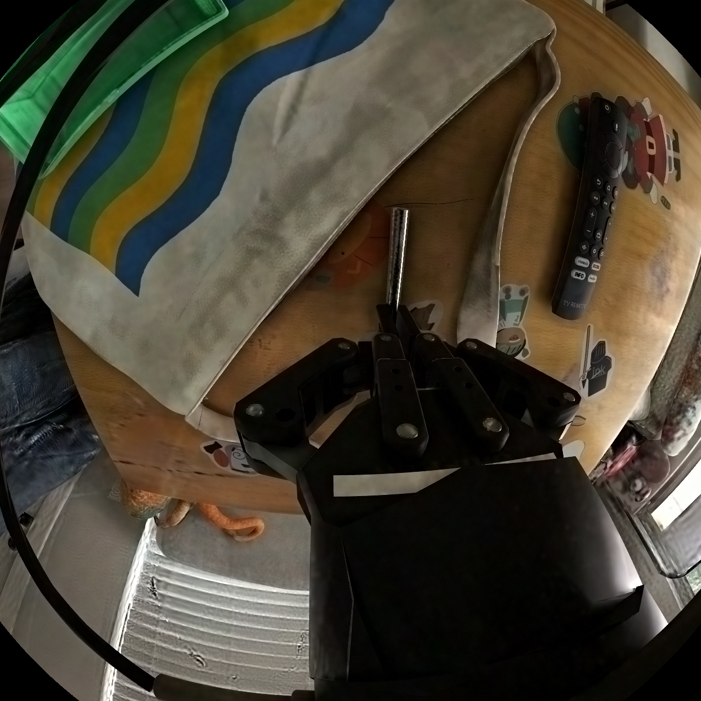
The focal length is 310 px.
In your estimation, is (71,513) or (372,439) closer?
(372,439)

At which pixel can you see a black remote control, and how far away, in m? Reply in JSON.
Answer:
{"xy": [604, 187], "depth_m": 0.123}

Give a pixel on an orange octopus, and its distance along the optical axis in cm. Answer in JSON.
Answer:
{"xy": [150, 508], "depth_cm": 71.4}

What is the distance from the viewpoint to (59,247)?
0.425 ft

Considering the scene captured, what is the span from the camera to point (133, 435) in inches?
8.89

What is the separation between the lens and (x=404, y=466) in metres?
0.07

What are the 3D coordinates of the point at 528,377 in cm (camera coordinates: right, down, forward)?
(6.9, 1.0, 10.5)

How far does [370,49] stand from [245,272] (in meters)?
0.14

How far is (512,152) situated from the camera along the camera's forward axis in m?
0.12

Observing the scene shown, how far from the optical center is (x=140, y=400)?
8.08 inches

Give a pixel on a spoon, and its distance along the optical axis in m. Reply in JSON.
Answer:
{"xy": [393, 284], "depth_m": 0.154}

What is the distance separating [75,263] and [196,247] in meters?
0.10

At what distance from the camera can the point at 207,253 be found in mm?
149

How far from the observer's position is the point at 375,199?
146 mm

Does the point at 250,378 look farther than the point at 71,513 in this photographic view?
No

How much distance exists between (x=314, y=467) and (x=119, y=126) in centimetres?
20.3

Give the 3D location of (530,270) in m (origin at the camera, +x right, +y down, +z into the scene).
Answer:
(0.115, -0.051, 0.168)

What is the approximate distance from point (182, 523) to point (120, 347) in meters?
1.02

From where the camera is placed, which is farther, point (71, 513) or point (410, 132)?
point (71, 513)

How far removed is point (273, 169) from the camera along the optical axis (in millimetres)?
129
